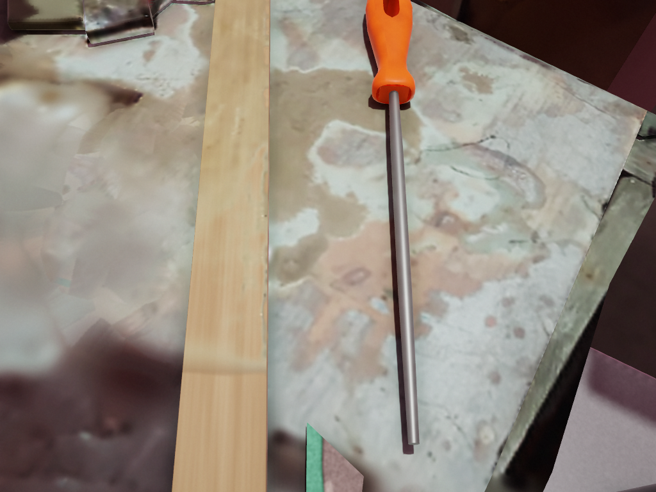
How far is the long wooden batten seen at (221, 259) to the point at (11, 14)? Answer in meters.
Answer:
0.252 m
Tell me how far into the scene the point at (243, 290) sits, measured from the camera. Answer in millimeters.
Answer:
246 mm
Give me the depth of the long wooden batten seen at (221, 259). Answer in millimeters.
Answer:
254 mm
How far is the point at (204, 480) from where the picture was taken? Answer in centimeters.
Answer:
20.5 cm
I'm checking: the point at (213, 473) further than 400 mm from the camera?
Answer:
no
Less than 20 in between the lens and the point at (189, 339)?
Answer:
yes
